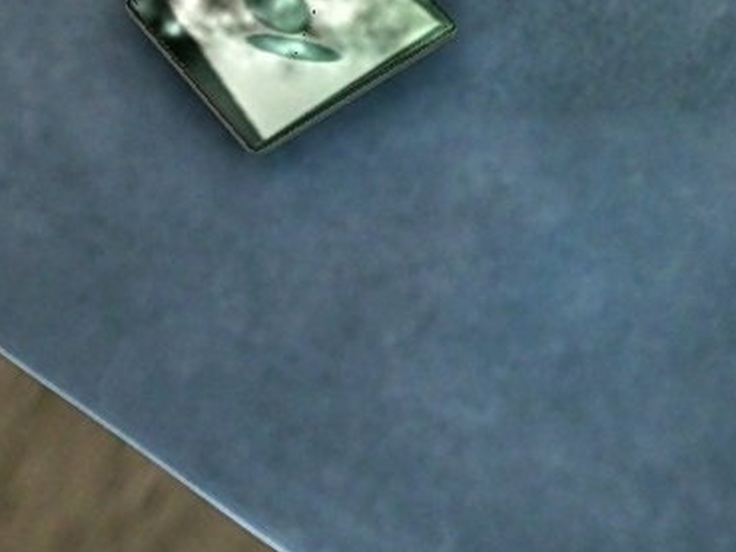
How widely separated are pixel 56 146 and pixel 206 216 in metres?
0.03

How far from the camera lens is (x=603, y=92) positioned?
101.7cm

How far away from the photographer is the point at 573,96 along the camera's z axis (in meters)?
1.02

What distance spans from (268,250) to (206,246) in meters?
0.01

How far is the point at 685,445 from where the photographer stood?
1.01 meters

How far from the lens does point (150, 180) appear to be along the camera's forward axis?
1.01m

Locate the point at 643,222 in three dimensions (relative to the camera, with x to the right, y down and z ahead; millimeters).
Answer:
(55, -11, 1013)

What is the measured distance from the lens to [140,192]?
3.324 feet

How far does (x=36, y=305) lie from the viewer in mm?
1010

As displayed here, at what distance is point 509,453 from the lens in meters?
1.01

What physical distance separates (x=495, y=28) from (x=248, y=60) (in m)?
0.05

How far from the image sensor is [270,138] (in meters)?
1.00

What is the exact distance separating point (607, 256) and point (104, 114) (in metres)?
0.10

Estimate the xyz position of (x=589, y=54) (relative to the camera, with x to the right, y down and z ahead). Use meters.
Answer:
(0.044, -0.044, 1.017)
